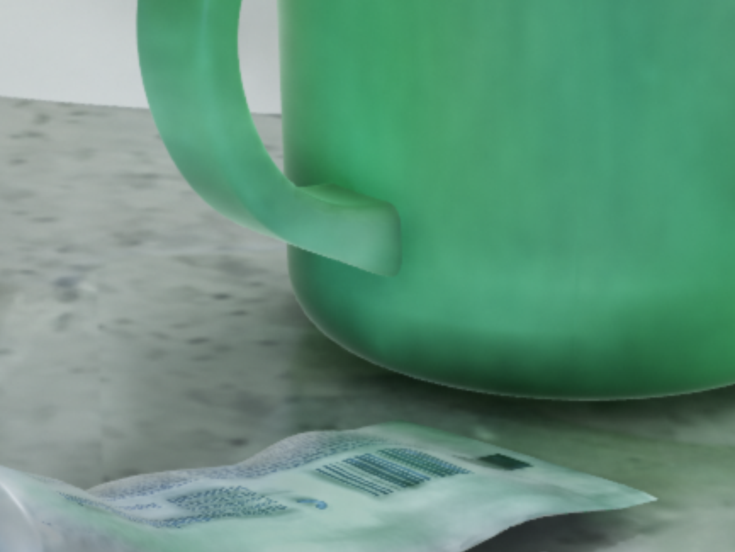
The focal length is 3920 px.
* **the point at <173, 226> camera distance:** 20 inches
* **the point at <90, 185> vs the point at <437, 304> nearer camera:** The point at <437, 304>
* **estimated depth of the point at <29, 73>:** 37 inches
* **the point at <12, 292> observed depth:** 19 inches
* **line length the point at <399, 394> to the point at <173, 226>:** 3 inches
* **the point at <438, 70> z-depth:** 17 inches
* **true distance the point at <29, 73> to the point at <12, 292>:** 18 inches
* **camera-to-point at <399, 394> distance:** 18 inches
